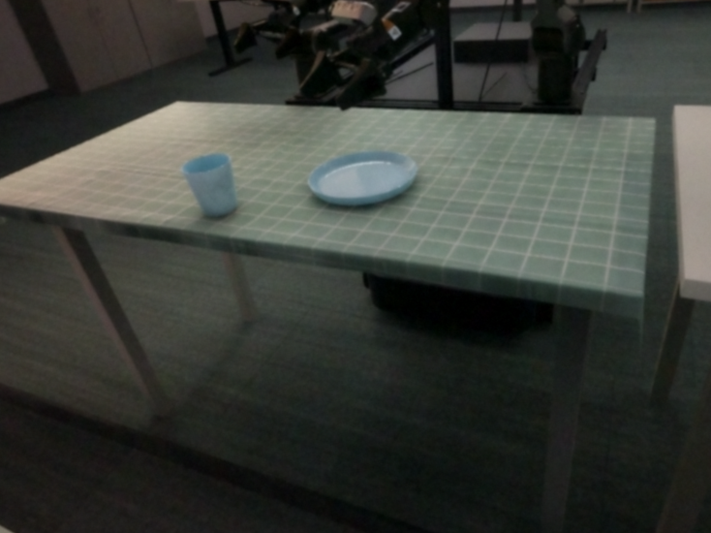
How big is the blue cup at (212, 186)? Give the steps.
True size ≈ 10.3 cm
Edges: (203, 156), (222, 215)
Size in the image = √((222 − 203)² + (215 − 156)²) = 62 px
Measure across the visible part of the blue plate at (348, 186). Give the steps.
True size ≈ 18.0 cm
Edges: (309, 177), (414, 177)
Size in the image = 414 − 309 = 105 px
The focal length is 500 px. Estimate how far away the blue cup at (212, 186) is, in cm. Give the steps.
Depth = focal length × true size ÷ size in the image = 500 × 10.3 ÷ 62 = 83.1 cm
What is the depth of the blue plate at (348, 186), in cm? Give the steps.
Depth = focal length × true size ÷ size in the image = 500 × 18.0 ÷ 105 = 85.7 cm
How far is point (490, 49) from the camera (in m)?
1.512
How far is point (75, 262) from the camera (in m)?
1.155
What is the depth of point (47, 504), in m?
1.244
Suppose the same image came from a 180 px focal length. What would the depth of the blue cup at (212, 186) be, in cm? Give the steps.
Depth = focal length × true size ÷ size in the image = 180 × 10.3 ÷ 62 = 29.9 cm
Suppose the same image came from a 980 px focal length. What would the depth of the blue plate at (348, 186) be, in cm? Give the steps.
Depth = focal length × true size ÷ size in the image = 980 × 18.0 ÷ 105 = 168.0 cm
